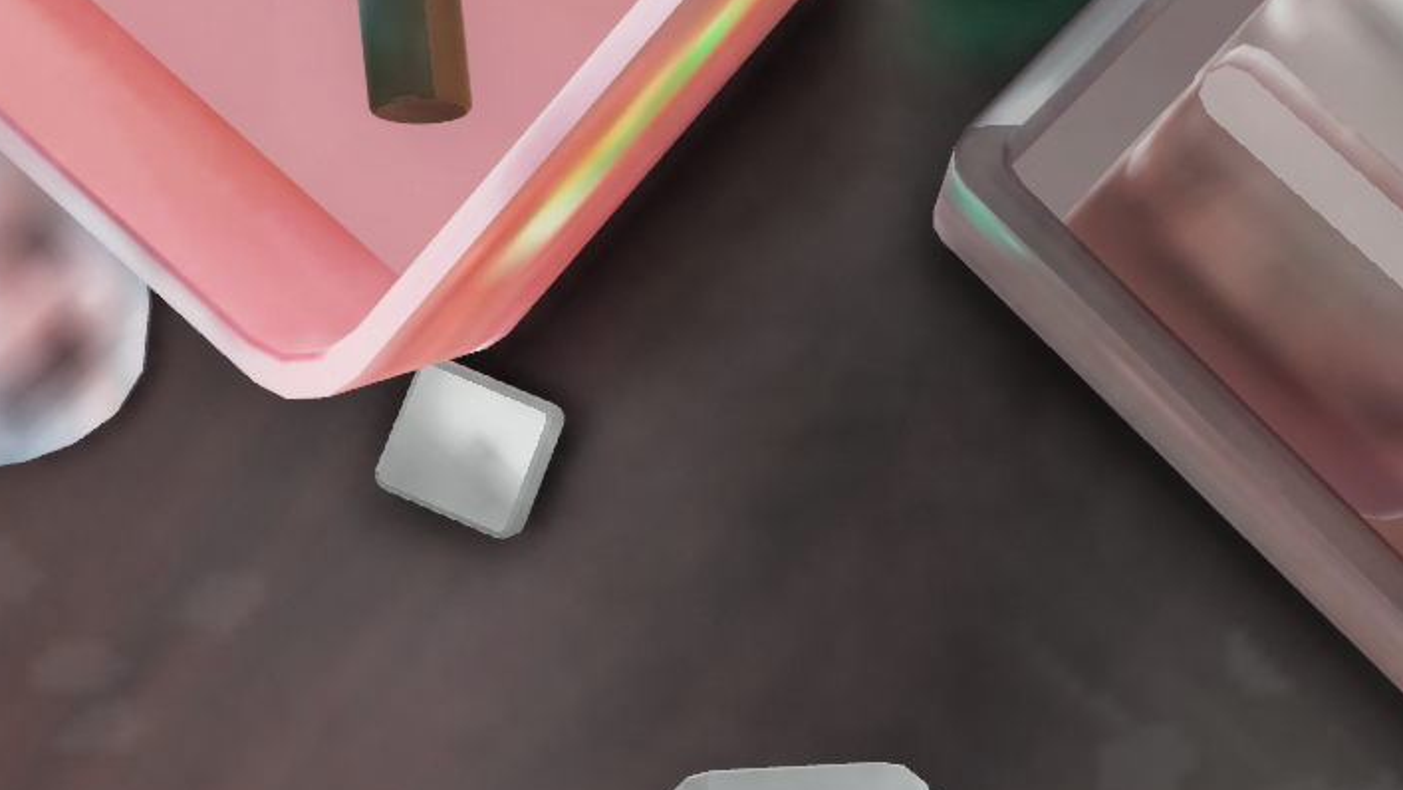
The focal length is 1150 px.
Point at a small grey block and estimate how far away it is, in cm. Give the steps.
Position in the image: (445, 429)
Endpoints: (397, 417), (542, 478)
Size in pixels = √((542 - 397)² + (478 - 417)²) = 157 px
Actual size ≈ 2.1 cm
Distance = focal length × actual size / size in pixels = 1150 × 2.1 / 157 = 15.4 cm
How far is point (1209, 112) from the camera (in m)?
0.10
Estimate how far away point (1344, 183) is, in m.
0.10
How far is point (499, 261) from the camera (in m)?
0.12
